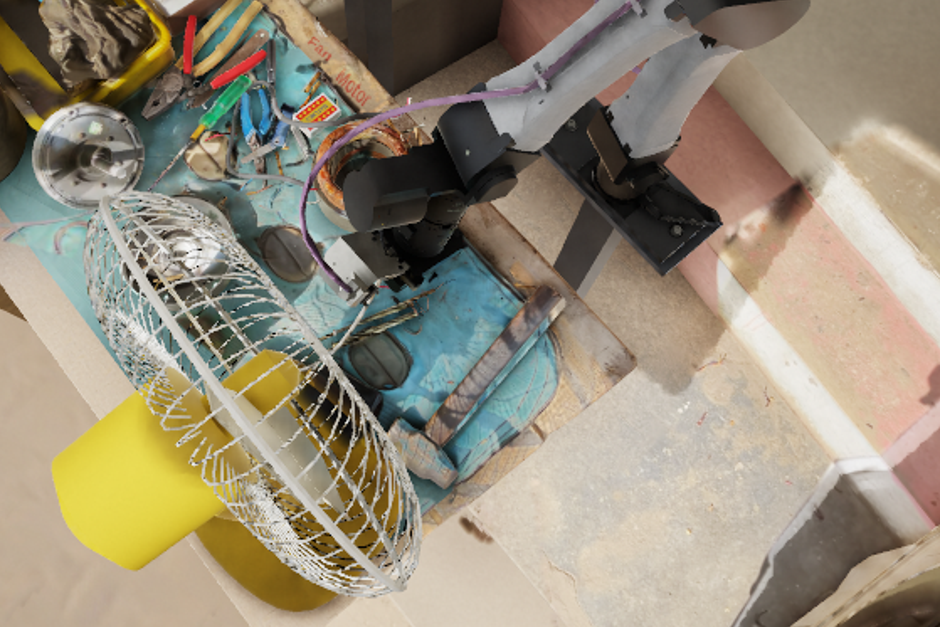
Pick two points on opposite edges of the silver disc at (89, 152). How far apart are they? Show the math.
Actual span ≈ 12.5 cm
Edges: (38, 182), (136, 126)
Span in the image = sqrt((136 - 38)^2 + (182 - 126)^2) = 113 px
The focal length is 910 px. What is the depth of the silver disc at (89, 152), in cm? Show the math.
Distance from the camera = focal length * actual span / span in the image = 910 * 12.5 / 113 = 100.7 cm
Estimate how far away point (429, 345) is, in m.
1.019
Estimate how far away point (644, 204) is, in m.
1.041
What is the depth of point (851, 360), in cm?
171.4
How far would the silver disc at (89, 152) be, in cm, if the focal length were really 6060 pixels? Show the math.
Distance from the camera = focal length * actual span / span in the image = 6060 * 12.5 / 113 = 670.4 cm
